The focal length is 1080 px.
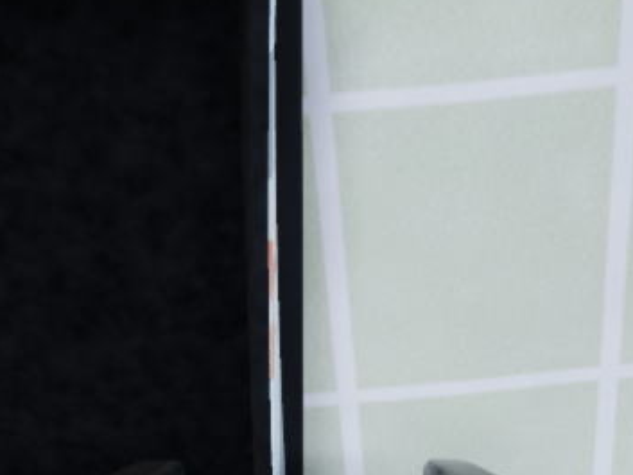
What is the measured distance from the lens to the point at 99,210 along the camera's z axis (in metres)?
0.141

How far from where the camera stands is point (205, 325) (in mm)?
150

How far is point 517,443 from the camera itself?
0.167 m

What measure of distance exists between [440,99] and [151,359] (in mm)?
55

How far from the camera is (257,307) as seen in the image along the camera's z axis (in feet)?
0.364

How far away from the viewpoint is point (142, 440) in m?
0.161

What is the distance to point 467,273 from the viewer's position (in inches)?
5.94

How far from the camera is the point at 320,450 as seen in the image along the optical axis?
166mm

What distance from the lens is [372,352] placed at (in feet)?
0.515

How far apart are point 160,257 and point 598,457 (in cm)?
7.7

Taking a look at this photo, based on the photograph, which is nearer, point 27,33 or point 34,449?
point 27,33

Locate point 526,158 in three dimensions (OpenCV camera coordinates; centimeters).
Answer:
(2.8, -1.0, 14.2)

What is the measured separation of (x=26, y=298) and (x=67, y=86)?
1.27 inches

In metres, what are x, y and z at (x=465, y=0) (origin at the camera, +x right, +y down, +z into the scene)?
(0.018, -0.029, 0.131)

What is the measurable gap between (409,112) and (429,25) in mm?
12

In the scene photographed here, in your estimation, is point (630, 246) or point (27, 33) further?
point (630, 246)

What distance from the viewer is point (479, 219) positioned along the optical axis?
0.147m

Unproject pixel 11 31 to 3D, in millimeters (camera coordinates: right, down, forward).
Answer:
(-36, -24, 128)

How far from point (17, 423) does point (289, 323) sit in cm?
4.4

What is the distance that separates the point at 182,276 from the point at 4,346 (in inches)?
1.10

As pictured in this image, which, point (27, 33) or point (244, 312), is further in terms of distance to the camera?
point (244, 312)
